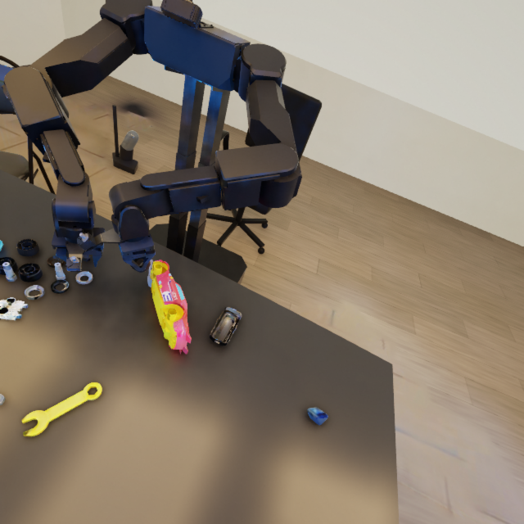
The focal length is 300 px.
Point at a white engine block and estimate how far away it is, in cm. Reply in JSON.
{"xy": [10, 313], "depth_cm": 66.6}
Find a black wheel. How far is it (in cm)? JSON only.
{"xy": [31, 251], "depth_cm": 79.1}
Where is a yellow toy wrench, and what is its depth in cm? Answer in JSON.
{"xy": [61, 409], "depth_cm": 57.8}
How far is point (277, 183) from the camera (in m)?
0.61
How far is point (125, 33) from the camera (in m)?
0.80
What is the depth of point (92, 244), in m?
0.61
